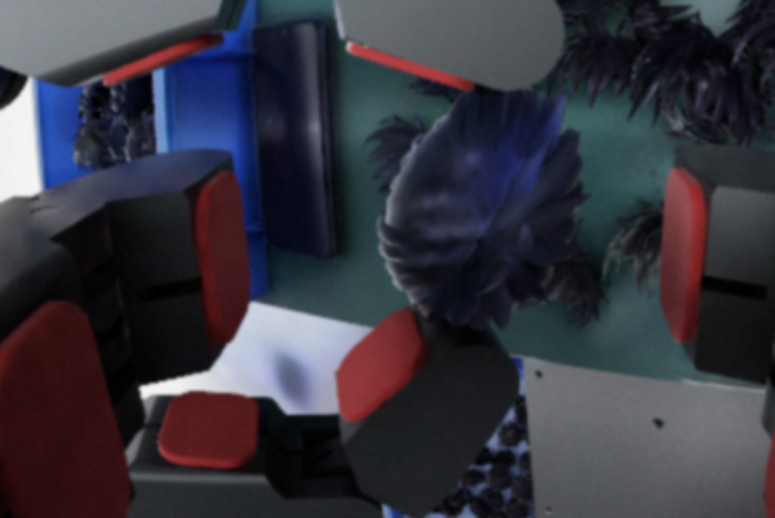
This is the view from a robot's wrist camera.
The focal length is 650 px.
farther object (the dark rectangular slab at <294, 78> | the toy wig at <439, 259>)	The dark rectangular slab
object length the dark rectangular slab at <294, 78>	164 mm
